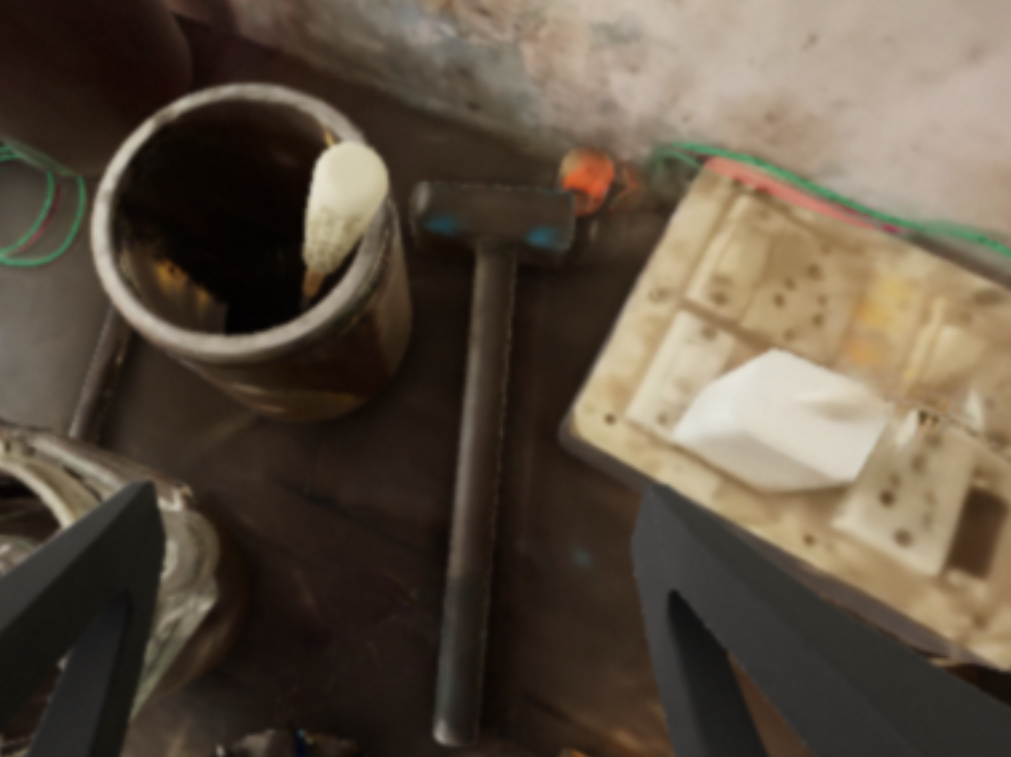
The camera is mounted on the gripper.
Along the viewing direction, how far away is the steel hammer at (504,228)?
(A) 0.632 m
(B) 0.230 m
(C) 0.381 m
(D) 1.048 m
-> (C)
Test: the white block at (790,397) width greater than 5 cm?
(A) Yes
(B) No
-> (A)
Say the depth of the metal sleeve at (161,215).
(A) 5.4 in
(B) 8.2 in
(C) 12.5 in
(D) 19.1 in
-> (C)
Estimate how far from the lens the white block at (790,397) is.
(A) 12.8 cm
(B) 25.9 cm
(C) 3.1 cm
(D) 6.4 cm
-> (B)
